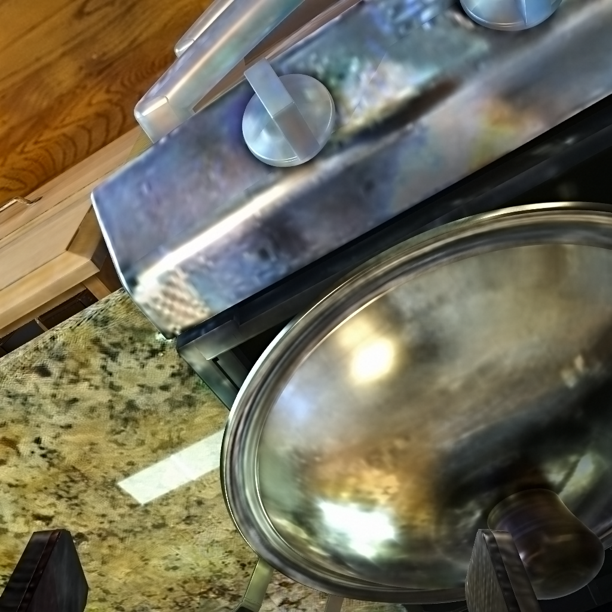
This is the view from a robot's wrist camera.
camera-to-surface at (316, 457) distance	0.238m.
the stove knob located at (291, 110) depth value	0.251m.
the surface at (409, 167) vs the surface at (374, 602) closest	The surface at (409, 167).
est. distance the stove knob located at (291, 110) to the surface at (143, 329)	0.164m.
depth difference (the surface at (143, 329) farther than the surface at (474, 496))	0.101m.
estimated depth of the surface at (592, 516)	0.258m.
